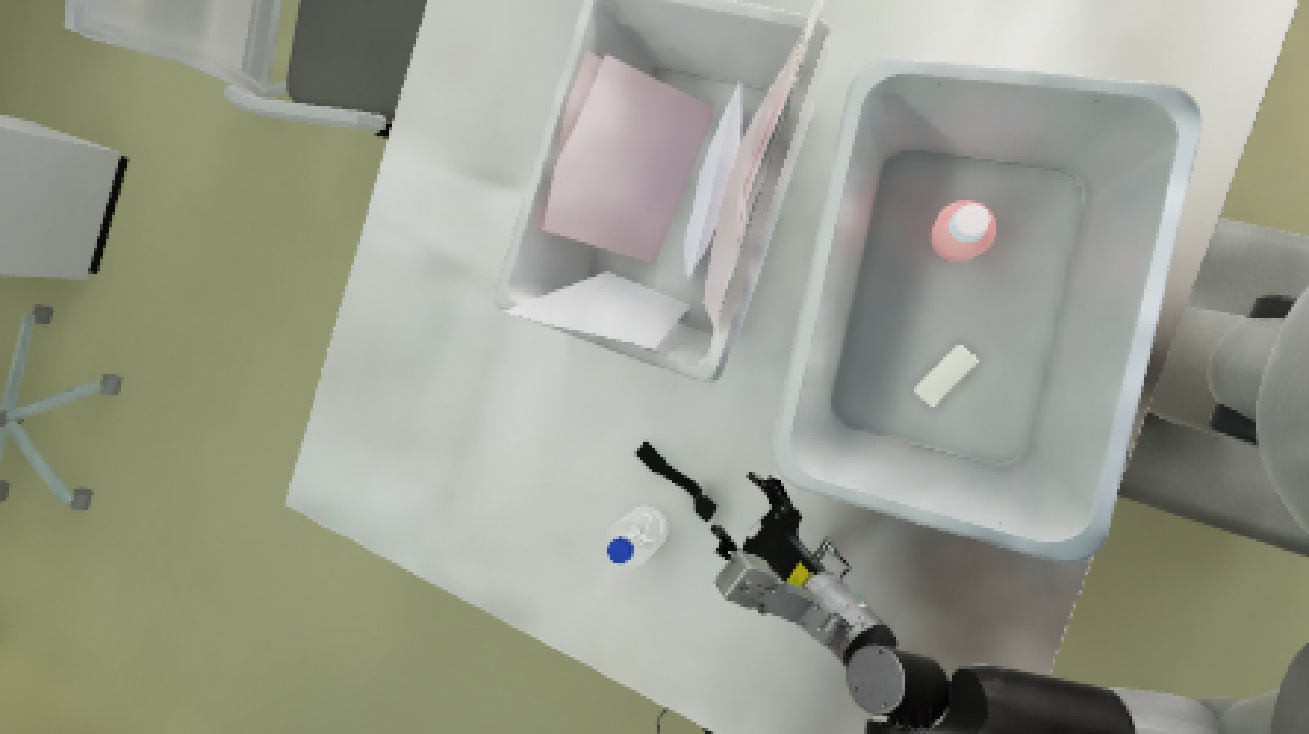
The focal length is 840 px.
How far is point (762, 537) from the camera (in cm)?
93.0
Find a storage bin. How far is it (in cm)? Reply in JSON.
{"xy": [897, 148], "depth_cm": 105.9}
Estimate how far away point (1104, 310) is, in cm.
83.7
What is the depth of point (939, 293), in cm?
104.5
